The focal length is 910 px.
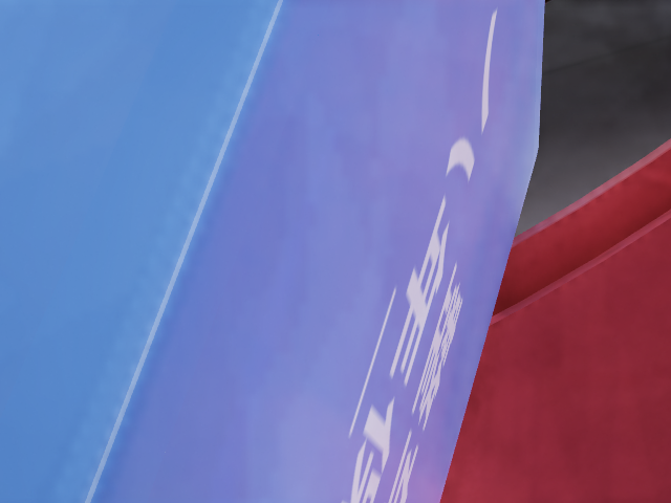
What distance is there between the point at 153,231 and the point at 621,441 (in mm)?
361

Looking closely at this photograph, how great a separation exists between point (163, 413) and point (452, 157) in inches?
5.18

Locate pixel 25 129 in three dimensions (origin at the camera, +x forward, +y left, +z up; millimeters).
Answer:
(96, 33, 13)

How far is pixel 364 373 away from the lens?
0.570ft

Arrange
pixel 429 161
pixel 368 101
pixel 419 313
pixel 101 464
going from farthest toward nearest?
pixel 419 313
pixel 429 161
pixel 368 101
pixel 101 464

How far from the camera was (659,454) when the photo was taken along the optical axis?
1.356ft

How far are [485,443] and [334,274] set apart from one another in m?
0.275

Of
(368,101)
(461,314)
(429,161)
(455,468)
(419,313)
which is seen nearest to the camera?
(368,101)

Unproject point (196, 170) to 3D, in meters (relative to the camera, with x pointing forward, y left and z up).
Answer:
(0.090, 0.014, 0.008)

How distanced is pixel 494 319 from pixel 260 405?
0.281 meters

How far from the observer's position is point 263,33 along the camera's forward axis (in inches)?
3.72

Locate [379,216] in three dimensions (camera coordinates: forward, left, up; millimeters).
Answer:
(156, -7, 6)

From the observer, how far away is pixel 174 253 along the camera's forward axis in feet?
0.287

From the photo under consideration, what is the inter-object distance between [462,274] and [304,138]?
16.5cm

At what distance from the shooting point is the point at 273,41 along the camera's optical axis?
95 millimetres

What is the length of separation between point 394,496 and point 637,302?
0.604 ft

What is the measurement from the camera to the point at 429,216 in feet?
0.652

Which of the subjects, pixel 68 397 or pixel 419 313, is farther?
pixel 419 313

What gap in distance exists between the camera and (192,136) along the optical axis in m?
0.091

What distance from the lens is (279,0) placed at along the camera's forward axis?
0.096 metres

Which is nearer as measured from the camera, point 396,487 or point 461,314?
point 396,487

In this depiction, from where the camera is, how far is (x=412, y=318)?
20.8 cm

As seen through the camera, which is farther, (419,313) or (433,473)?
(433,473)
